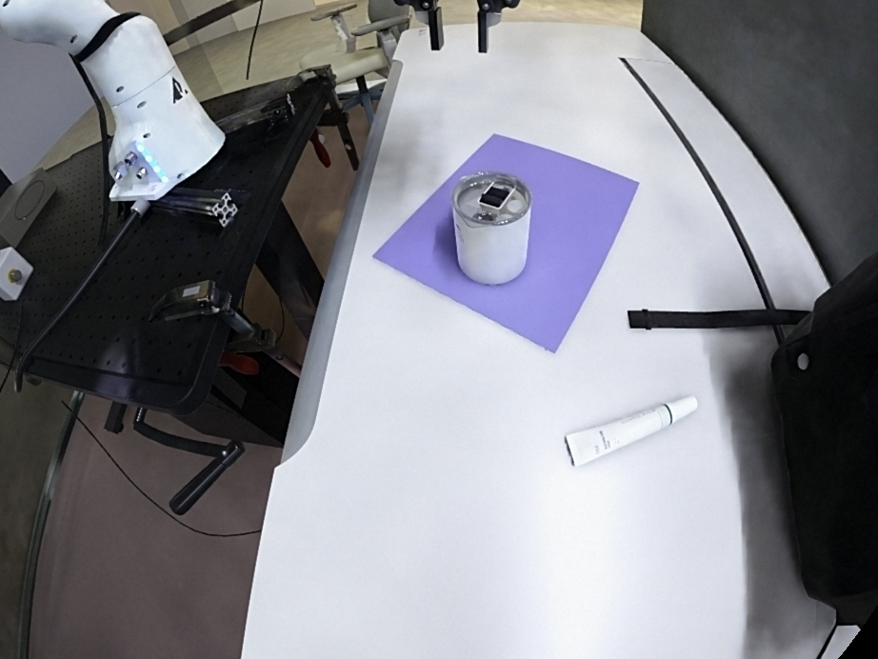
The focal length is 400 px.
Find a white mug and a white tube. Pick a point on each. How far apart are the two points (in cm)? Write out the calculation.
White mug: pixel (479, 250), depth ~ 41.3 cm
White tube: pixel (601, 440), depth ~ 31.8 cm
Offset in the image plane ~ 20.9 cm
Depth offset = 41.3 - 31.8 = 9.5 cm
Straight-line distance = sqrt(offset in the image plane**2 + depth offset**2) = sqrt(20.9**2 + 9.5**2) = 23.0 cm
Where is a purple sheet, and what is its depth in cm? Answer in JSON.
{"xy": [579, 207], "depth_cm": 50.2}
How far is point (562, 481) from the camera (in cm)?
31.7
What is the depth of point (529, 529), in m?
0.30
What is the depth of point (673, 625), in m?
0.20
